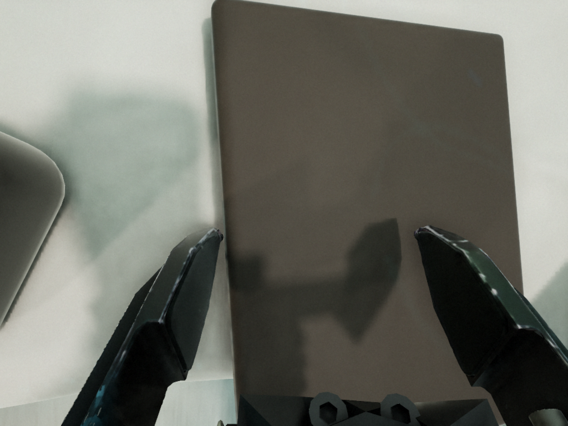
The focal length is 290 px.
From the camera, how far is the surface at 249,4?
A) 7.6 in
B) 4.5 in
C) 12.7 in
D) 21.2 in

B

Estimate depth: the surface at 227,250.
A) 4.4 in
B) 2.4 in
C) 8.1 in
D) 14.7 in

A

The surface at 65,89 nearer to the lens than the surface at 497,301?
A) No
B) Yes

A

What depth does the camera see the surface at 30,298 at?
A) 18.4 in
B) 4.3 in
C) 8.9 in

B

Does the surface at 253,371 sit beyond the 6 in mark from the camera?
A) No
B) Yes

A

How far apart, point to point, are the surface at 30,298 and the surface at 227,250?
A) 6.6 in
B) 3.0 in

B

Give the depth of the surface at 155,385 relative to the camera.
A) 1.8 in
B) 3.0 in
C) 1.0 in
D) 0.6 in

B

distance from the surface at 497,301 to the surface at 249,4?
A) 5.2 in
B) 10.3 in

A

